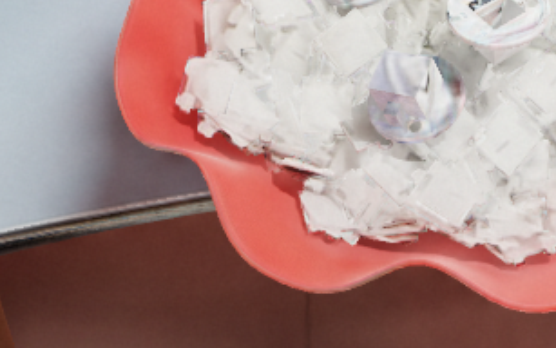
Question: Depth estimate for the spot at pixel <506, 182>, please.
A) 189 mm
B) 324 mm
C) 111 mm
D) 65 mm
Answer: B

Question: Depth to the spot at pixel <406, 107>, please.
A) 550 mm
B) 325 mm
Answer: B

Question: Now find how far the thin white square seen at <361, 129> is from the spot at pixel <288, 254>.
A) 108 mm
B) 222 mm
C) 453 mm
D) 53 mm
Answer: D

Question: What is the depth value of the loose white housing seen at <497, 6>?
A) 331 mm
B) 500 mm
Answer: A

Question: From the camera's point of view, is the thin white square seen at <361, 129> more than 250 mm away?
A) Yes
B) No
Answer: A

Question: I'd like the distance from the camera to the spot at pixel <149, 38>.
A) 796 mm
B) 348 mm
C) 526 mm
D) 230 mm
Answer: B

